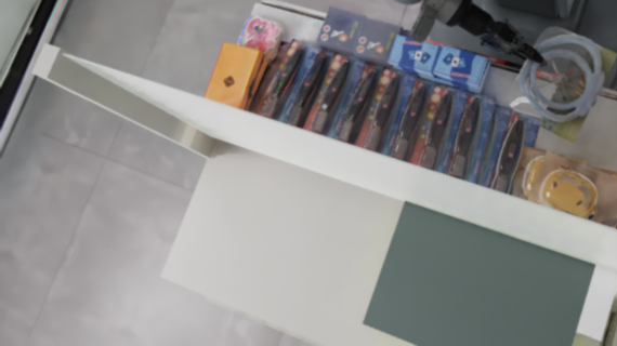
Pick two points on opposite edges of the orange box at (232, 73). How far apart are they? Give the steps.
Real size ≈ 9.1 cm
Endpoints: (214, 67), (255, 82)
Apparent size = √((255 − 214)² + (82 − 67)²) = 44 px
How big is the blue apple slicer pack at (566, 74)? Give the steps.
Real size ≈ 18.2 cm
Endpoints: (541, 126), (585, 37)
Apparent size = √((585 − 541)² + (126 − 37)²) = 99 px
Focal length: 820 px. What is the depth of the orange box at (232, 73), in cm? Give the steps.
Distance = focal length × real size ÷ apparent size = 820 × 9.1 ÷ 44 = 169.6 cm
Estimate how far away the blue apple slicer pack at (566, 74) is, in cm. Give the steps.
Distance = focal length × real size ÷ apparent size = 820 × 18.2 ÷ 99 = 150.7 cm
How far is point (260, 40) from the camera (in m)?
1.757
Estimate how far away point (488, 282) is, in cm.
147.2
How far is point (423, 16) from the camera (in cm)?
146.4
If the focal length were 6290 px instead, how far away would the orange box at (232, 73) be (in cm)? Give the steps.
Distance = focal length × real size ÷ apparent size = 6290 × 9.1 ÷ 44 = 1300.9 cm
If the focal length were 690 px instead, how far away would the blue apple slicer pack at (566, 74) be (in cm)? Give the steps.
Distance = focal length × real size ÷ apparent size = 690 × 18.2 ÷ 99 = 126.8 cm
